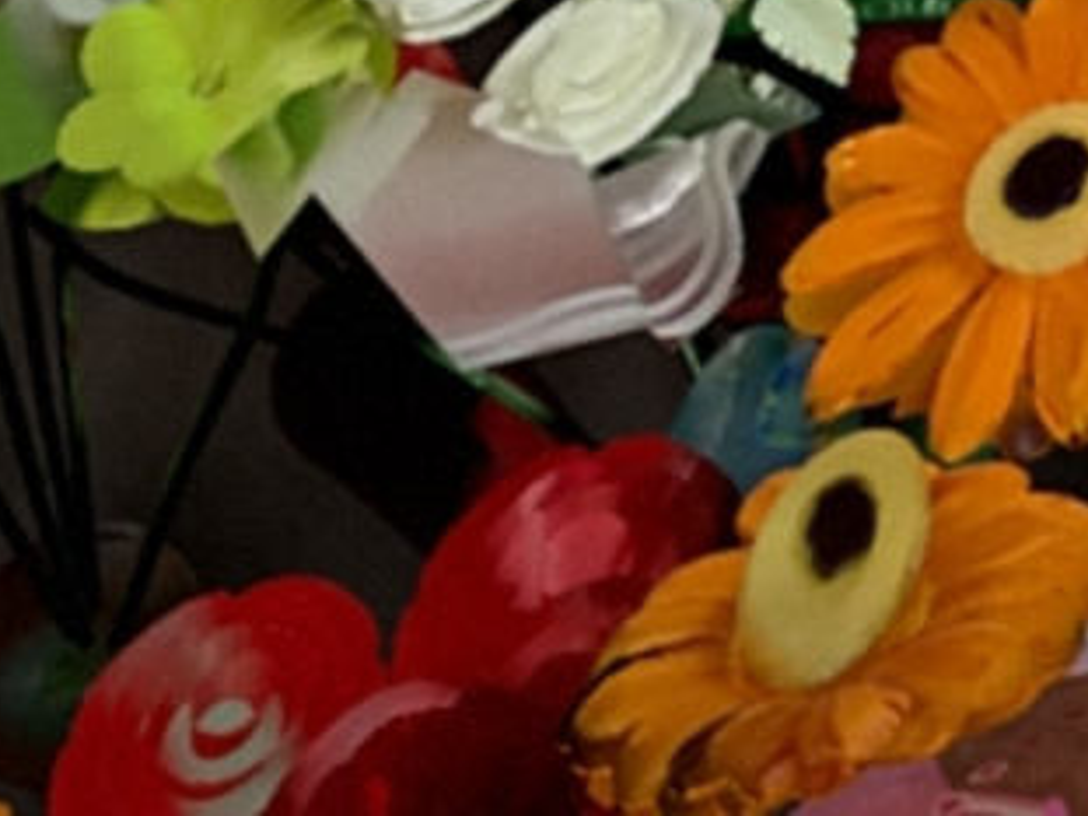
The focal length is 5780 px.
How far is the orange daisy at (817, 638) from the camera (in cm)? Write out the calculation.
Physical span ~ 8.5 cm
Endpoints: (581, 770), (1071, 497)
Apparent span = sqrt((1071 - 581)**2 + (770 - 497)**2) = 561 px
Depth = focal length * physical span / apparent span = 5780 * 8.5 / 561 = 87.6 cm
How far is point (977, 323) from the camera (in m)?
0.94
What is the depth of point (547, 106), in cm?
96.1
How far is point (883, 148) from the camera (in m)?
0.98
